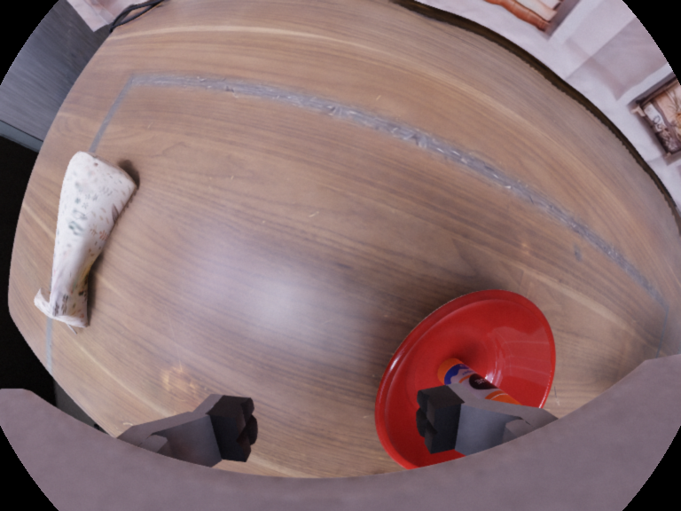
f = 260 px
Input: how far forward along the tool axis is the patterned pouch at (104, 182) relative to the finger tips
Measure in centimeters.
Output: 9.5
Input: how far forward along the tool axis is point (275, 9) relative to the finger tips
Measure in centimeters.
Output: 13.1
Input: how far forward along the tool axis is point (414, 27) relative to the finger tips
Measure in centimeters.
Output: 13.0
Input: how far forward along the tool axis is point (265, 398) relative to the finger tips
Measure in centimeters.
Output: 13.1
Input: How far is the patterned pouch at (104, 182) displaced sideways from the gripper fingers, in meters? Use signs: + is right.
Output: -0.227
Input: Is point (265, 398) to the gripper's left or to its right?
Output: left
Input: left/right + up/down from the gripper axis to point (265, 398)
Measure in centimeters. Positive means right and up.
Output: [-6.2, -6.7]
